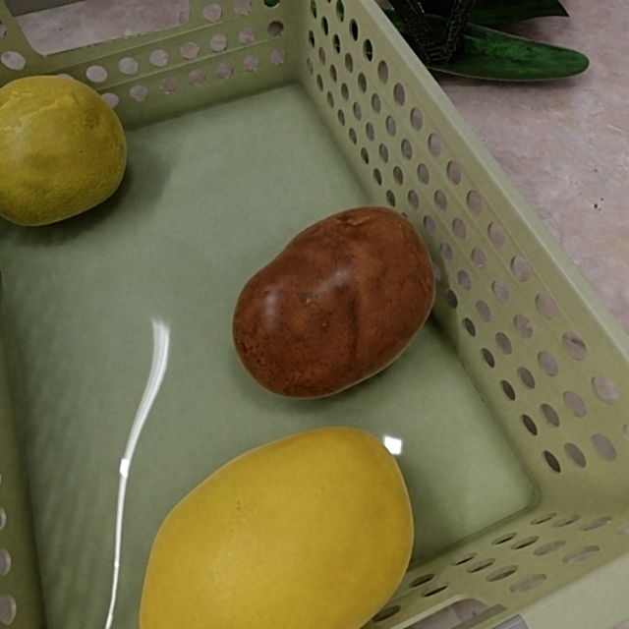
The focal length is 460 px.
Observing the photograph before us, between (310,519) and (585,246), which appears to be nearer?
(310,519)

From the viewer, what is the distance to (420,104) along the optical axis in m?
0.175

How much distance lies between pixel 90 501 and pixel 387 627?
0.118 metres

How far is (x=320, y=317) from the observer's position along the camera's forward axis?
156mm

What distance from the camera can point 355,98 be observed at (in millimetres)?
224

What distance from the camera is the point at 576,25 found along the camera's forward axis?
1.057 feet

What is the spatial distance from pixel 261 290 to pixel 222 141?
138 millimetres

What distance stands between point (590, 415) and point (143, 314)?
0.181 m

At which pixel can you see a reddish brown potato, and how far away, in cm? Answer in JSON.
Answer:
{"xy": [295, 342], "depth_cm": 15.6}

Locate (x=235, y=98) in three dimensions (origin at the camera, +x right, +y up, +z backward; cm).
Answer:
(-4.8, 13.2, -27.9)

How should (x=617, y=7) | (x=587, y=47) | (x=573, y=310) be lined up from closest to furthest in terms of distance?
1. (x=573, y=310)
2. (x=587, y=47)
3. (x=617, y=7)

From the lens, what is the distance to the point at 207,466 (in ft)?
0.591

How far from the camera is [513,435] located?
18.9 centimetres

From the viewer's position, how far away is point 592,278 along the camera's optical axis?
0.233 metres

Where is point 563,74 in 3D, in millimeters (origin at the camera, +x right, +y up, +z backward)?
(154, 149, -282)

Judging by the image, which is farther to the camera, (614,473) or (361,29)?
(361,29)

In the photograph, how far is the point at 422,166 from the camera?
0.264 metres

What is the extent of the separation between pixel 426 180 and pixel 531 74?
103 mm
